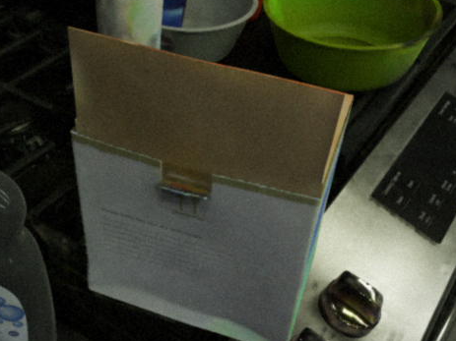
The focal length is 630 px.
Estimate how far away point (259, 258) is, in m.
0.392
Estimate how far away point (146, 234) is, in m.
0.420
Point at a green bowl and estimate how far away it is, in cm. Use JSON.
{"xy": [348, 22], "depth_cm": 81.3}
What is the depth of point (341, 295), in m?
0.510
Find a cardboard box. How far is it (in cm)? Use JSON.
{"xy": [184, 157], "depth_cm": 35.7}
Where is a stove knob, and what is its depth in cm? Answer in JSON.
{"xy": [361, 310], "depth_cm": 50.6}
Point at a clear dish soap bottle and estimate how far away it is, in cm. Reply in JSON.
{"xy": [2, 315], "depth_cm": 48.9}
